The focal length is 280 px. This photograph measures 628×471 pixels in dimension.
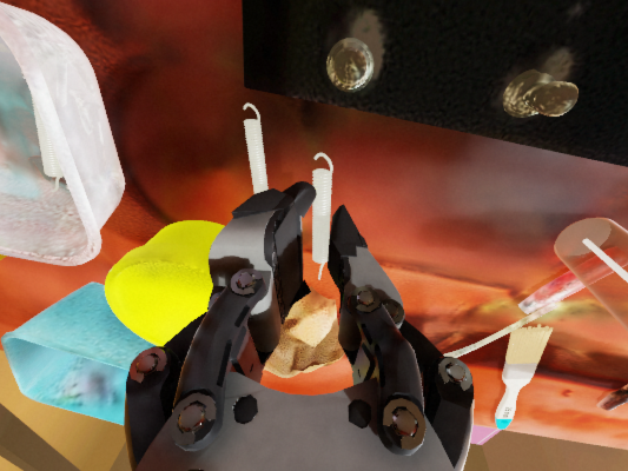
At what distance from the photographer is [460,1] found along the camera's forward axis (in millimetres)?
85

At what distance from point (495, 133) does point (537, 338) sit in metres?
0.184

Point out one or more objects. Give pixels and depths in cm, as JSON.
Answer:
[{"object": "flat paintbrush", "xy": [521, 352], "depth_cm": 21.6}, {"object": "clear bottle", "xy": [625, 279], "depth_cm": 11.8}, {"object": "spring", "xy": [319, 221], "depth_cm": 12.6}]

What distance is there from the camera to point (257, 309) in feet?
0.273

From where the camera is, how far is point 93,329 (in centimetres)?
20.2

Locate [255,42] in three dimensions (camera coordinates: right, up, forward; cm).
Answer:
(-2.1, 7.0, 10.2)

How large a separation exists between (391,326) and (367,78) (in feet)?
0.274

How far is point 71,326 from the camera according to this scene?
19.7cm

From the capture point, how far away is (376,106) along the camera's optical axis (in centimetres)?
10.9

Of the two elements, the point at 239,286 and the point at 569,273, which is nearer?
the point at 239,286

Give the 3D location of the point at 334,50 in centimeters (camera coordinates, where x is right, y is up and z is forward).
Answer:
(0.7, 6.4, 9.6)

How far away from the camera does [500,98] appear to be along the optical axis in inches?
3.94

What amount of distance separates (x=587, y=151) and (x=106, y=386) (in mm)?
376

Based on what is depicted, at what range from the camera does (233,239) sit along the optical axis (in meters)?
0.086

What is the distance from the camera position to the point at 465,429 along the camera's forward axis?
0.215 feet

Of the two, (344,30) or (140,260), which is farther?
(140,260)

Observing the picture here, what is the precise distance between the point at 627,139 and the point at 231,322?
15.8 cm

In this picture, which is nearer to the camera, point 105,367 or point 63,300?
point 63,300
